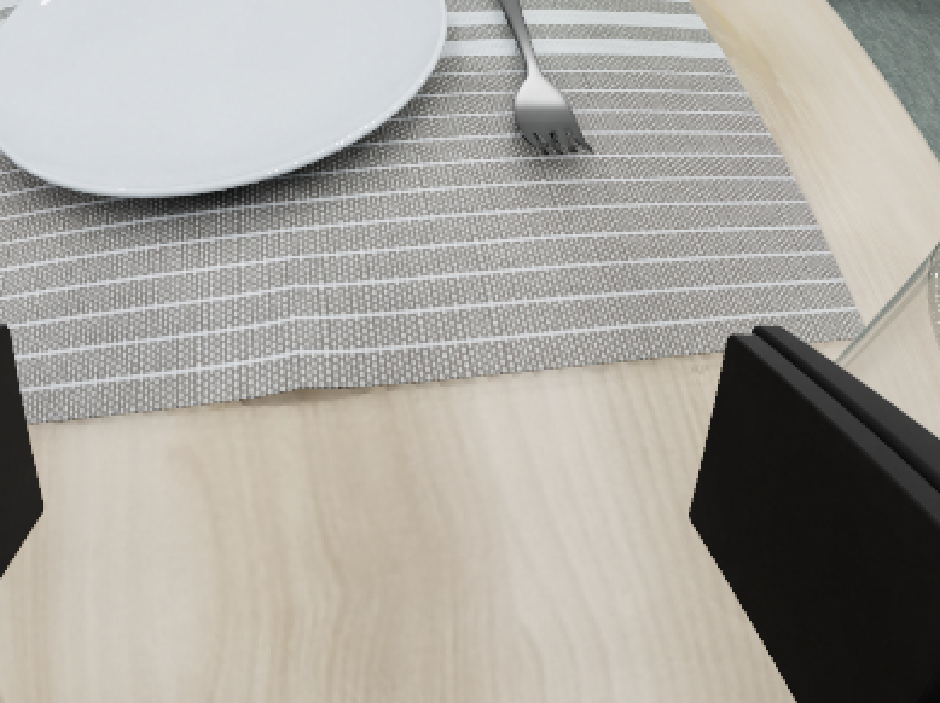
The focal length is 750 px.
Prompt: Current distance from fingertips to the white round plate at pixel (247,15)?
[a] 110.6 cm
[b] 56.4 cm
[c] 28.8 cm
Response: c

Prompt: Within 4 cm, is the end effector aimed at the silver metal fork?
[a] No
[b] Yes
Response: a

Prompt: Is the arm lined up on the spot at pixel (47,329), give or take 5 cm?
[a] Yes
[b] No
Response: b

Prompt: How much more must the gripper move forward for its fingers to be level with the silver metal fork?
[a] 23.9 cm
[b] 34.3 cm
[c] 49.3 cm
Response: a

